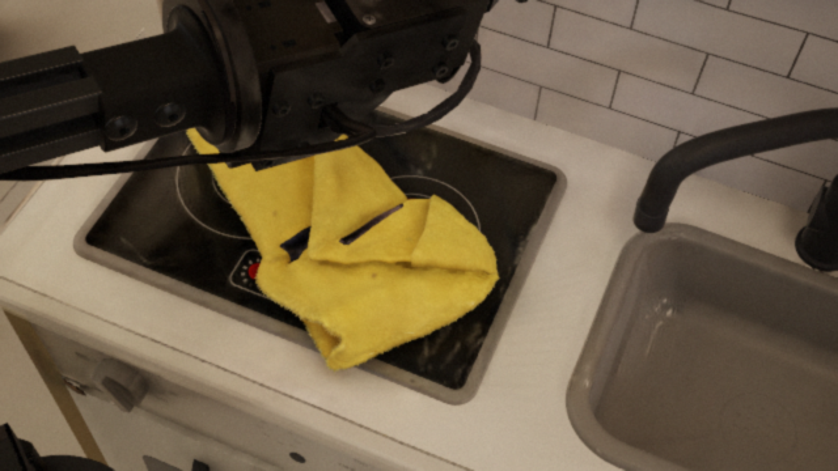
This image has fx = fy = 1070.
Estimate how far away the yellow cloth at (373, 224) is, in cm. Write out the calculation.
True size ≈ 12.5 cm
Edge pixels: (256, 275), (438, 197)
Size in the image = √((438 - 256)² + (275 - 197)²) = 198 px
Distance from the camera = focal length × true size / size in the image = 1070 × 12.5 / 198 = 67.6 cm
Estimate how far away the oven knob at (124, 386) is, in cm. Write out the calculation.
True size ≈ 3.6 cm
Edge pixels: (99, 362), (141, 402)
Size in the image = √((141 - 99)² + (402 - 362)²) = 58 px
Distance from the camera = focal length × true size / size in the image = 1070 × 3.6 / 58 = 66.4 cm
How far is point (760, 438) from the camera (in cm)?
69.9
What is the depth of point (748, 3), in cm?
61.8
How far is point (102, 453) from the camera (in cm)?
85.1
